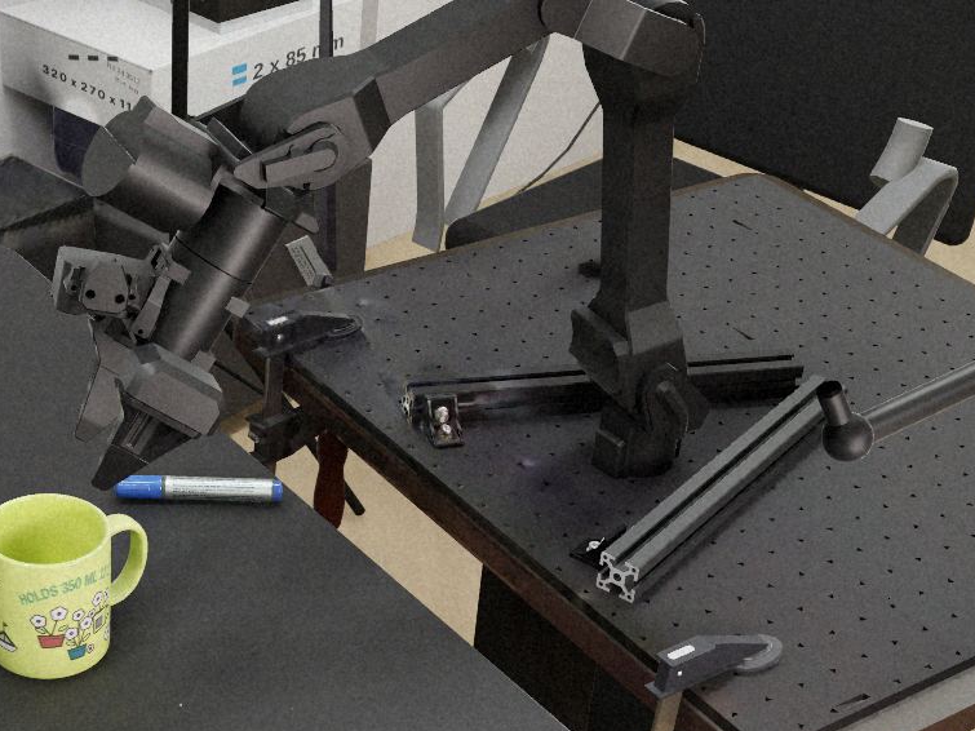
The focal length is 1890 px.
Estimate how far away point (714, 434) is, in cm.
150.4
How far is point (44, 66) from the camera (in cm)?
271.8
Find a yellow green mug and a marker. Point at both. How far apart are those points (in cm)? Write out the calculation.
Yellow green mug: at (57, 575), depth ~ 122.9 cm
Marker: at (172, 484), depth ~ 145.5 cm
Gap across the image ~ 8.1 cm
Depth gap = 145.5 - 122.9 = 22.6 cm
Total distance = sqrt(gap across the image**2 + depth gap**2) = sqrt(8.1**2 + 22.6**2) = 24.0 cm
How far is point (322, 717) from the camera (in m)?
1.263
